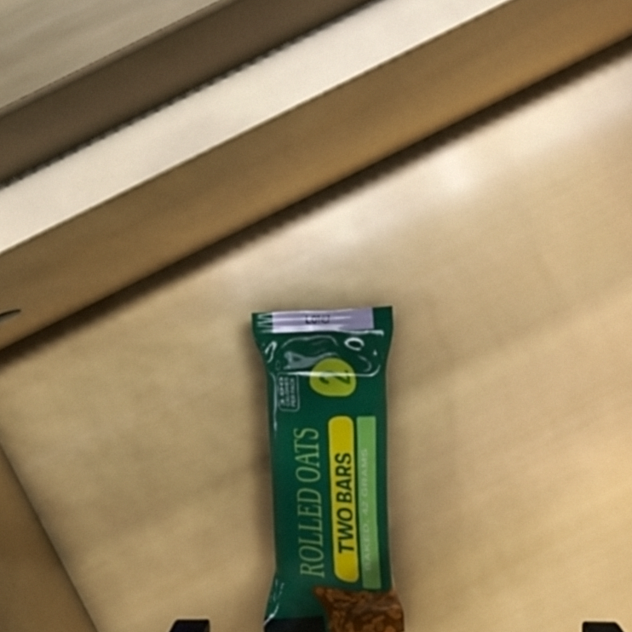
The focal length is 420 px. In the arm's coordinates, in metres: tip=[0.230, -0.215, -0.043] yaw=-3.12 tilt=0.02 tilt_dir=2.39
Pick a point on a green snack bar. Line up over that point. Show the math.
Green snack bar: pixel (352, 551)
Where the gripper would land: (377, 494)
Error right in the image: about -0.008 m
Error up in the image: about -0.020 m
Image right, in the arm's axes = (cos(yaw), sin(yaw)) = (cos(-3.12), sin(-3.12)) = (-1.000, -0.022)
Image up, in the arm's axes = (-sin(yaw), cos(yaw)) = (0.022, -1.000)
Move = error right * image right + error up * image up = -0.008 * (-1.000, -0.022) + (-0.020) * (0.022, -1.000) = (0.008, 0.020) m
Target = tip + move = (0.230, -0.215) + (0.008, 0.020) = (0.238, -0.195) m
Length of the move = sqrt(0.008^2 + 0.020^2) = 0.022 m
Lined up to begin with (within 0.02 m)? 0.022 >= 0.02, so no
